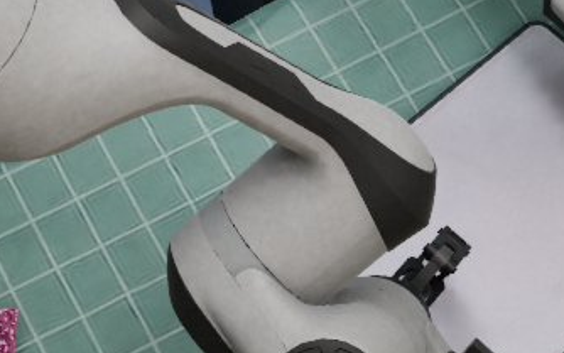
**Question:** How far is it from the spot at pixel column 559, row 70 over to the spot at pixel column 151, row 183? Answer in m.
**Answer:** roughly 0.34 m

**Question:** Please report the distance between the lens and the spot at pixel column 323, row 10. Answer in m.
**Answer:** About 1.81 m.

**Question:** Give me the range from the camera to the spot at pixel column 222, row 70. Answer in m.
**Answer:** Approximately 1.26 m.

